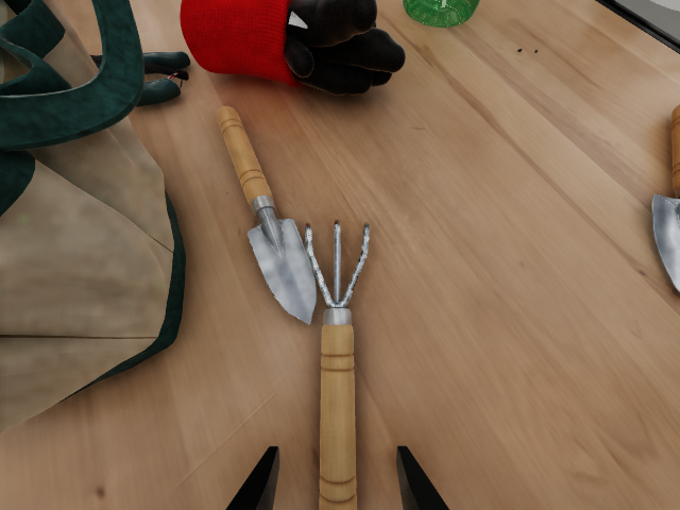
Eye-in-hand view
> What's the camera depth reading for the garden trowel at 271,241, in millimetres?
Around 158 millimetres.
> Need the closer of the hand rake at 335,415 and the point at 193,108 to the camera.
The hand rake at 335,415 is closer.
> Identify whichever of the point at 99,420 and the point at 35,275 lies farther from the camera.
Farther: the point at 99,420
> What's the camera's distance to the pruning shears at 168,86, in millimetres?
199 millimetres from the camera.
